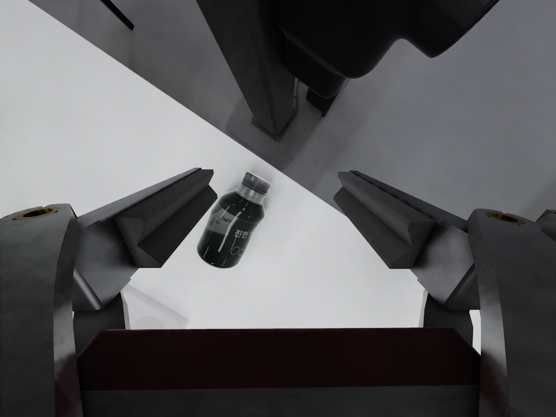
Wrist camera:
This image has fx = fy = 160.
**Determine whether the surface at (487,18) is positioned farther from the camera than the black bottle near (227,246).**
yes

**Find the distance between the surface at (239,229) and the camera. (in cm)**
20.6 cm

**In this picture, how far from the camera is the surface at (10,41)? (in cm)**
24.2 cm

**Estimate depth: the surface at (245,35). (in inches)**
12.2 in

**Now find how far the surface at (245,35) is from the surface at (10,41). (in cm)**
35.0 cm

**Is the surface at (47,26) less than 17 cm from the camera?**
no

